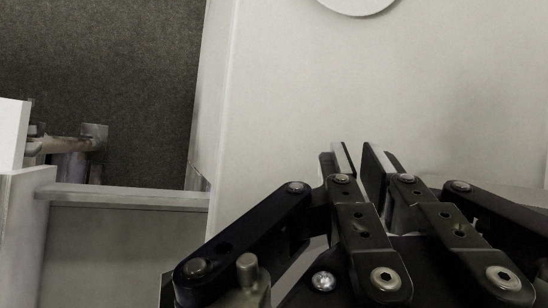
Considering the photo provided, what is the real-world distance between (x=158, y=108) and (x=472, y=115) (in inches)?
40.43

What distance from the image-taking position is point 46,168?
0.474 meters

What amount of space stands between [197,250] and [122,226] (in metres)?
0.501

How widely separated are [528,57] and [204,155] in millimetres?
590

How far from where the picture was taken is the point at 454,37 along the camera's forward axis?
474mm

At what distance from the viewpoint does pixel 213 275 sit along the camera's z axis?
0.082 meters

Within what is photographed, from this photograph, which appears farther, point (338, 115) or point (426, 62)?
point (426, 62)

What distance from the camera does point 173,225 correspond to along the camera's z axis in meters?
0.554

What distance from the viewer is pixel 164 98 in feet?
3.956

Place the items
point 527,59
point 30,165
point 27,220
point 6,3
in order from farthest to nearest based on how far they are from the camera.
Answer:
point 6,3
point 30,165
point 527,59
point 27,220

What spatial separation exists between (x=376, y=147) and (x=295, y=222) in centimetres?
6.3

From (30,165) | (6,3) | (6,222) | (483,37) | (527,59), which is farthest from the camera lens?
(6,3)

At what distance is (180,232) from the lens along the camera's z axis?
558mm

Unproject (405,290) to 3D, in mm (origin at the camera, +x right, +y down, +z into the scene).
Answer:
(27, 28, 65)

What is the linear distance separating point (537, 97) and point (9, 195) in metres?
0.781

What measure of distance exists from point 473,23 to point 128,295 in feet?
2.297

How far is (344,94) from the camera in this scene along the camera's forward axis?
1.381 feet

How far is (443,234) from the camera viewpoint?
0.084 m

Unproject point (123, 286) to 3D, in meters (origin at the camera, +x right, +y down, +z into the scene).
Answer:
(-0.241, 0.214, 0.535)

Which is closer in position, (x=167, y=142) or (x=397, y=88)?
(x=397, y=88)

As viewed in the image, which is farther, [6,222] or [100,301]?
[100,301]

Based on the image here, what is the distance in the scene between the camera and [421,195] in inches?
4.36

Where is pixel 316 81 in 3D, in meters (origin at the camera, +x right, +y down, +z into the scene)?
(0.055, -0.094, 0.408)
